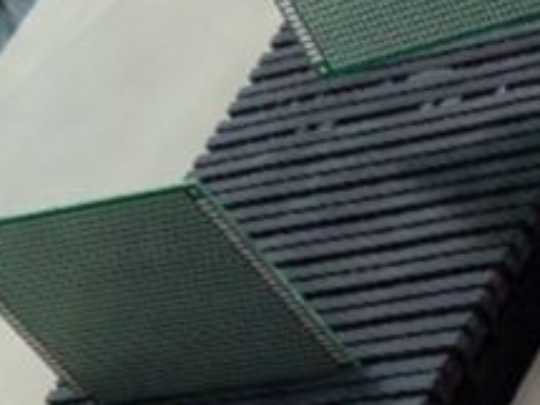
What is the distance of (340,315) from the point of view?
1054mm

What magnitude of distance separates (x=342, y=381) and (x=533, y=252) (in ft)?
0.212

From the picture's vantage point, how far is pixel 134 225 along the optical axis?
1024 mm

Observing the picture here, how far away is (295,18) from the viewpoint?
3.667 feet

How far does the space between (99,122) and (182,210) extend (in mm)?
323

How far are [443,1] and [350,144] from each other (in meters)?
0.065

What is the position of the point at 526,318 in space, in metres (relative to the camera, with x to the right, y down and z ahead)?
(0.072, 0.032, 1.024)

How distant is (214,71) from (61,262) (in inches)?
9.83

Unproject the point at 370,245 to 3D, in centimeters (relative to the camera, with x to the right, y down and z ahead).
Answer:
(2.9, 1.3, 107.3)

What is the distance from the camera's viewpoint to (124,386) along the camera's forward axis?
1095 millimetres

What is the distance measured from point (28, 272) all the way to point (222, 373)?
0.064 meters

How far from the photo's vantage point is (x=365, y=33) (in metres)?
1.107

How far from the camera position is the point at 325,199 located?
111.1 cm

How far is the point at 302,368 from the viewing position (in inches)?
40.99

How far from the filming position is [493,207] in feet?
3.421

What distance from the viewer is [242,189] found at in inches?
45.40

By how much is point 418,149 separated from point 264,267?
0.104 meters

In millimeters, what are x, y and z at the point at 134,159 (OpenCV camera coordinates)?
(-48, -15, 1284)
